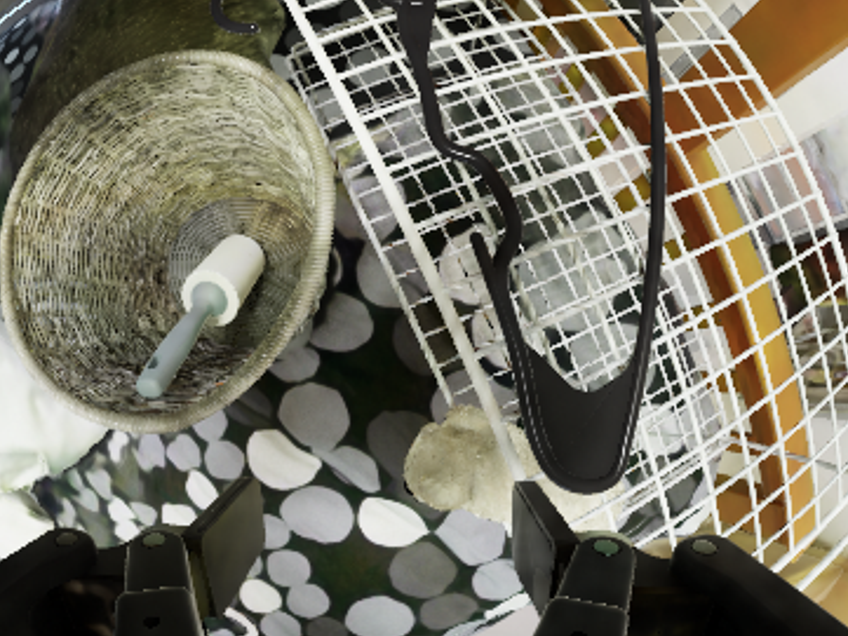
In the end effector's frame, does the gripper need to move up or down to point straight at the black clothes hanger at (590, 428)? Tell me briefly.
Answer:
Move up.
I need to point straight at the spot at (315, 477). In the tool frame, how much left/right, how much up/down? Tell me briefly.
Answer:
Shift 10.3cm to the left and 14.1cm down.
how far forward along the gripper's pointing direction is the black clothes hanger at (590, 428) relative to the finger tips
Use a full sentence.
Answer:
The along-axis distance from the fingertips to the black clothes hanger at (590, 428) works out to 3.7cm.
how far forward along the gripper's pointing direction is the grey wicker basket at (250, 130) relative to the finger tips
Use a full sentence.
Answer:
The along-axis distance from the fingertips to the grey wicker basket at (250, 130) works out to 23.1cm.
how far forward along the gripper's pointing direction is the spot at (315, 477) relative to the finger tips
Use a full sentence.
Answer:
The along-axis distance from the fingertips to the spot at (315, 477) works out to 35.4cm.
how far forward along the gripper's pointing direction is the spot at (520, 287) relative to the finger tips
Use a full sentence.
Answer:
The along-axis distance from the fingertips to the spot at (520, 287) works out to 5.0cm.
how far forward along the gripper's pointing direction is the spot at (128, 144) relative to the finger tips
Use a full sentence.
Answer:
The along-axis distance from the fingertips to the spot at (128, 144) works out to 20.7cm.
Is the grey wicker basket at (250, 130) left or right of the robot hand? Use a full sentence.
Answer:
With respect to the fingers, the grey wicker basket at (250, 130) is located on the left.
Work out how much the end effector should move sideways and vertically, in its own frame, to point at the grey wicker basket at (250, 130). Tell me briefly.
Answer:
Move the gripper 13.1cm to the left and 21.4cm up.
